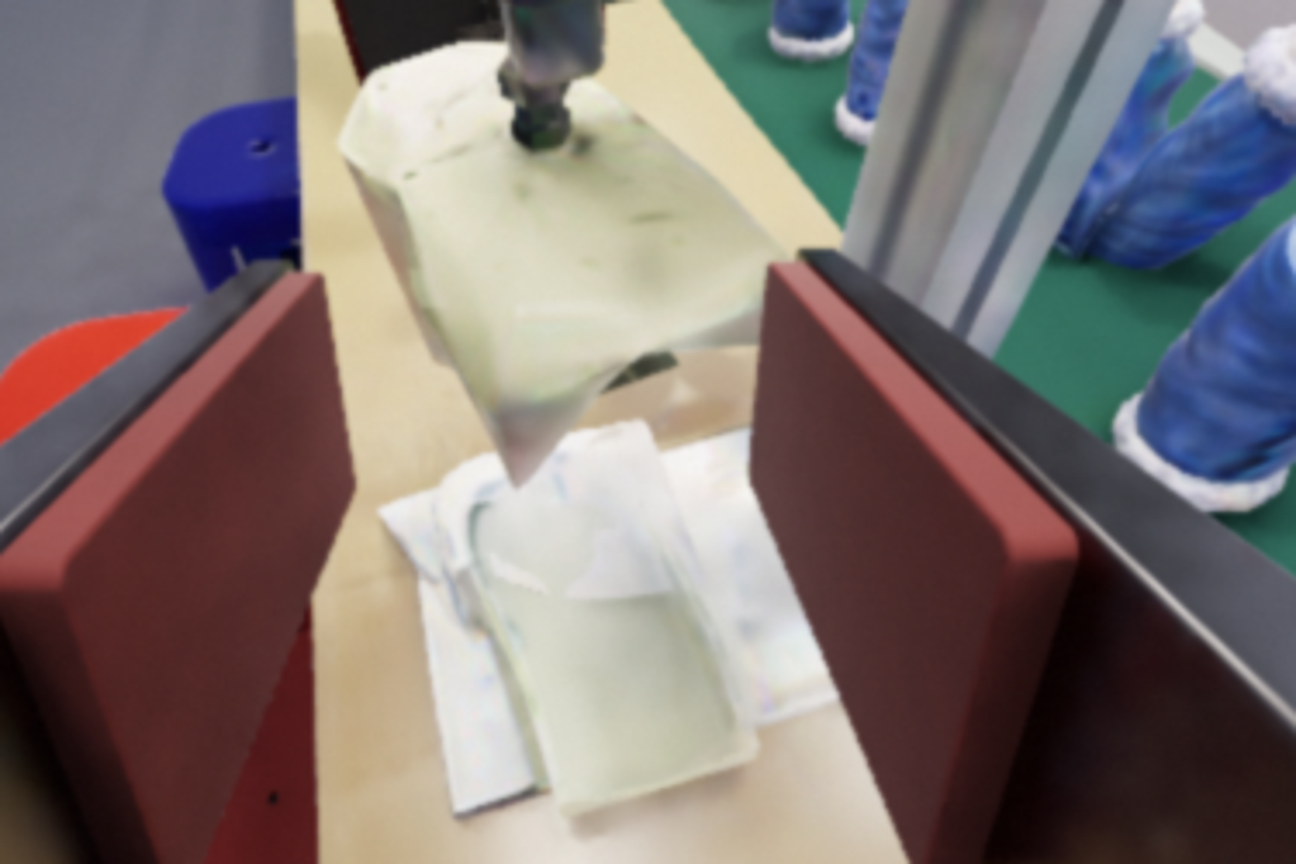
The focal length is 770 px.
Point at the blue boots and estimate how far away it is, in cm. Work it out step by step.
Location: (1214, 184)
Opposite edges: (1200, 100), (1263, 200)
Apparent size = sqrt((1263 - 1200)^2 + (200 - 100)^2) = 118 px
Real size ≈ 6.5 cm
Distance from the camera = focal length * real size / apparent size = 770 * 6.5 / 118 = 42.4 cm
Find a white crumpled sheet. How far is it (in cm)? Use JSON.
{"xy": [609, 468], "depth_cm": 35.6}
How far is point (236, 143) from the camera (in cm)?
133.1
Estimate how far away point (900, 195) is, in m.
0.230
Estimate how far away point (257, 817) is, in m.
0.778
